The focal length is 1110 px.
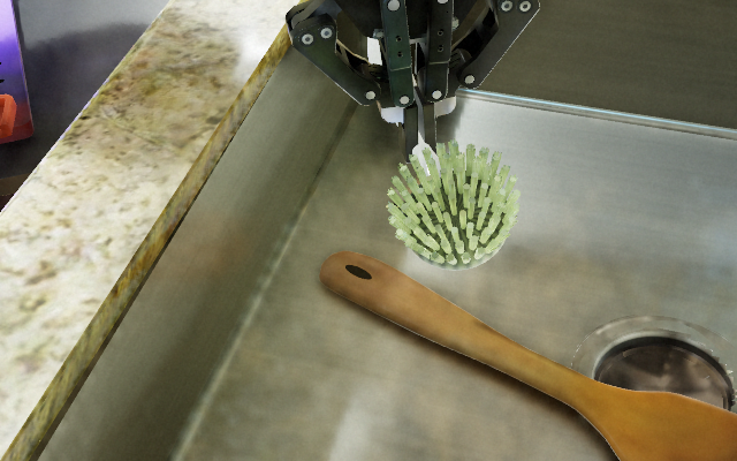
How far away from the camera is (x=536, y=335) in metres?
0.729

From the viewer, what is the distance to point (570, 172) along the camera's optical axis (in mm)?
841

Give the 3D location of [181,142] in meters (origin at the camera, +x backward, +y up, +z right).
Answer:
(-0.633, 0.050, -0.107)

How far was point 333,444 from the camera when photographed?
667 millimetres

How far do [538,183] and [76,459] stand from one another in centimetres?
42.6

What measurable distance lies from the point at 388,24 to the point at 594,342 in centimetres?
28.6

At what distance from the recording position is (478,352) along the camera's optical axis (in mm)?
704

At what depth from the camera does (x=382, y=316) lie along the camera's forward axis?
0.735 metres

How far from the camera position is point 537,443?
0.667m

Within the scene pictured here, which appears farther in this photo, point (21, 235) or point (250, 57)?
point (250, 57)

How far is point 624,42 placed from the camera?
2.744 feet

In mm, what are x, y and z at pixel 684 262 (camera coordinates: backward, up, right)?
(-772, -22, 220)

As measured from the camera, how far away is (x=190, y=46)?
2.308 feet

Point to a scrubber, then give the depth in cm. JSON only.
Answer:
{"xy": [433, 213], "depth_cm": 57.1}

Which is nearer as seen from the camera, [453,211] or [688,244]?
[453,211]

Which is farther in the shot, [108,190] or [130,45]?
[130,45]

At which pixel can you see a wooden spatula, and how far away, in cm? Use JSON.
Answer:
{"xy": [357, 281], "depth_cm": 75.1}

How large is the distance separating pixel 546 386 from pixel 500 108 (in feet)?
0.950

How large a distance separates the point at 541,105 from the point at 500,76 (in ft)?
0.135
